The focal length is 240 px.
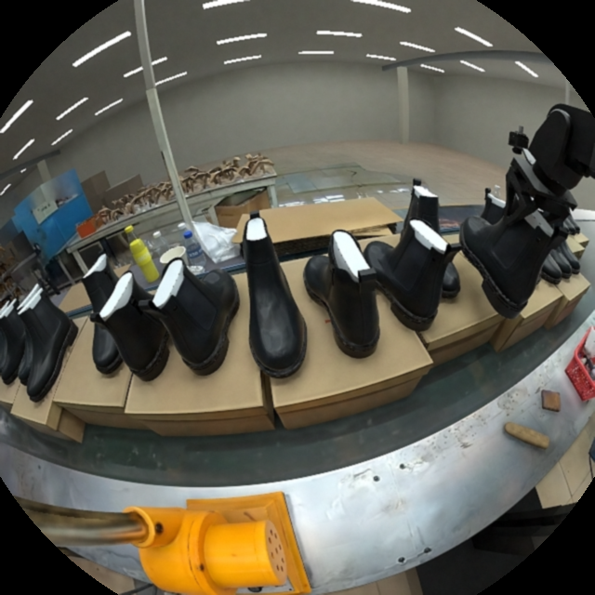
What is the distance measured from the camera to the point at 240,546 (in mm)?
139

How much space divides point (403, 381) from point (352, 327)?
0.14m

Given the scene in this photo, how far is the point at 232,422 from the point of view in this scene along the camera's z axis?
35.3 cm

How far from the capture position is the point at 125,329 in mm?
292

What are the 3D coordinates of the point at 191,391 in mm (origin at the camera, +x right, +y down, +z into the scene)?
(-168, 150, 335)

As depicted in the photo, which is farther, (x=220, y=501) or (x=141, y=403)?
(x=141, y=403)

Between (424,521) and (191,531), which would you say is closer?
(191,531)

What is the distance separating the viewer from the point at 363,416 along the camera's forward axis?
0.40m

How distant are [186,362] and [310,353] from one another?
0.650 ft

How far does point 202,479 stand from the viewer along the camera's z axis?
32.6 cm

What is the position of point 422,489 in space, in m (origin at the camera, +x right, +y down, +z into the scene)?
(0.205, 0.315, 0.265)

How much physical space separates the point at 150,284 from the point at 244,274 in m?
0.49

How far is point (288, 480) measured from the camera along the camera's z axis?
1.028 feet

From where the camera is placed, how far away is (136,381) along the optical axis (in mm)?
351

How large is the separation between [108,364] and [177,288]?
0.25 meters

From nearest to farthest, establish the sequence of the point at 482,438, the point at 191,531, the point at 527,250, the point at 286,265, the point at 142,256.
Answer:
the point at 191,531
the point at 527,250
the point at 482,438
the point at 286,265
the point at 142,256

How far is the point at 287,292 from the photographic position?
39.6 centimetres
